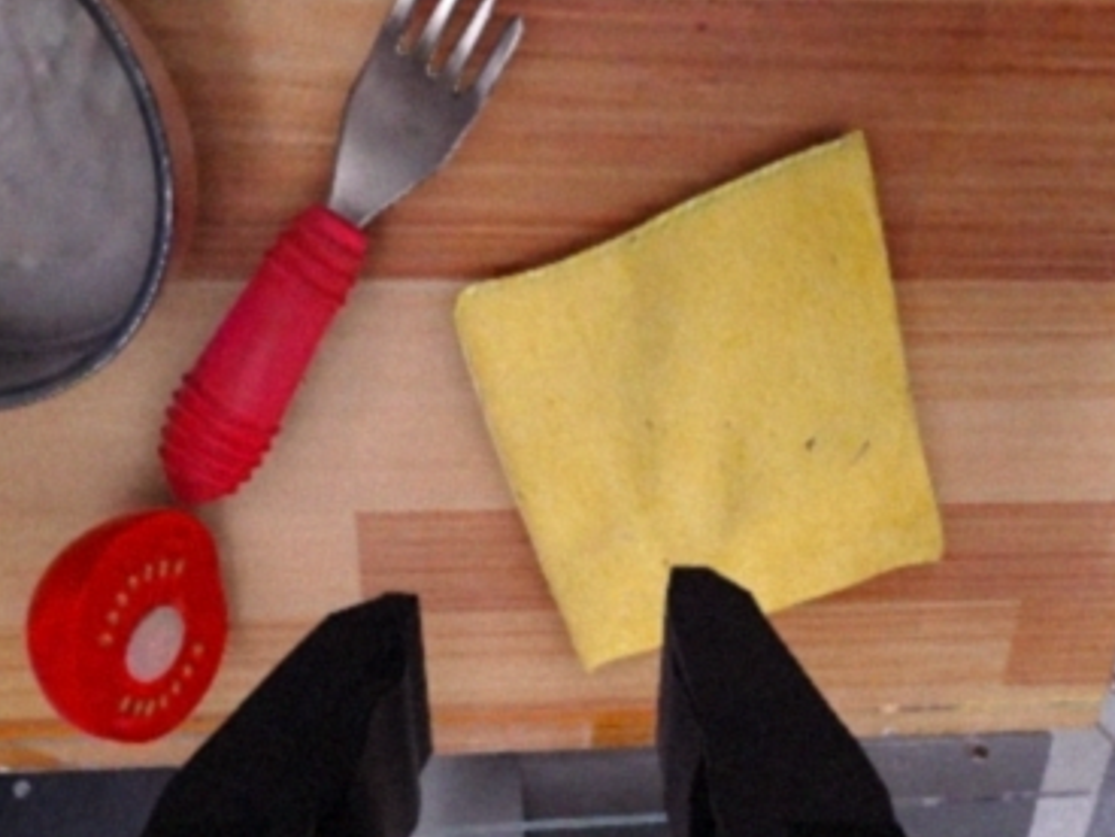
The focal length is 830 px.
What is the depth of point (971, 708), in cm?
25.4
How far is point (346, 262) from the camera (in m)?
0.181
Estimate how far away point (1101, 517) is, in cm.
23.2
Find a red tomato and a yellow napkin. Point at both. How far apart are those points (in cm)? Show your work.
Red tomato: at (140, 580), depth: about 18.7 cm
Yellow napkin: at (668, 356), depth: about 19.9 cm
Offset across the image: about 13.2 cm
Depth offset = 19.9 - 18.7 = 1.2 cm
Straight-line distance = sqrt(offset across the image^2 + depth offset^2) = sqrt(13.2^2 + 1.2^2) = 13.3 cm
